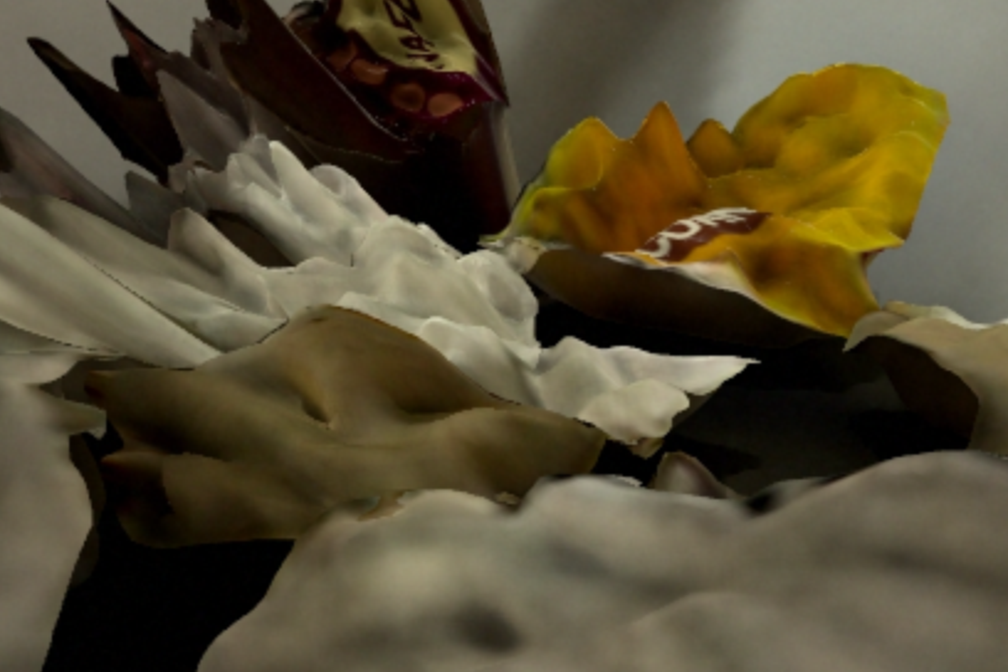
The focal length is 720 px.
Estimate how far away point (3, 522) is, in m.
0.067
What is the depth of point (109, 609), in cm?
8.9
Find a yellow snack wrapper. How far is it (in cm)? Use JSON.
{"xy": [641, 233], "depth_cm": 22.5}
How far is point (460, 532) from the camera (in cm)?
6.3
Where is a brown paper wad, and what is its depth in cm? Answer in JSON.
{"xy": [263, 426], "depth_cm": 8.9}
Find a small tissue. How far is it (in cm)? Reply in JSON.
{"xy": [623, 374], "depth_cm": 14.4}
